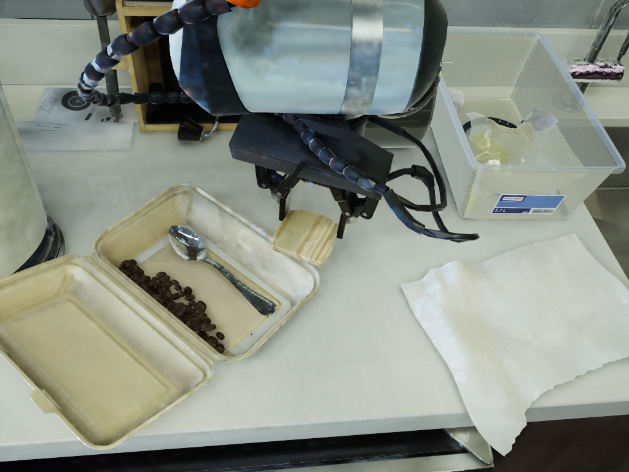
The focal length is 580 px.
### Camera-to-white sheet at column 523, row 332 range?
~0.675 m.

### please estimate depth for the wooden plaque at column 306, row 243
~0.631 m.

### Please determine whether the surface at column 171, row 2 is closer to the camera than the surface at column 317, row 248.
No.

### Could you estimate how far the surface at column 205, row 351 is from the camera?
~0.579 m.

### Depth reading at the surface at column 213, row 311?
~0.662 m.

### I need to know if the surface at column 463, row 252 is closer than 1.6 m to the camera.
Yes.

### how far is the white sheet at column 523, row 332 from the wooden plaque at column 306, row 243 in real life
~0.276 m.

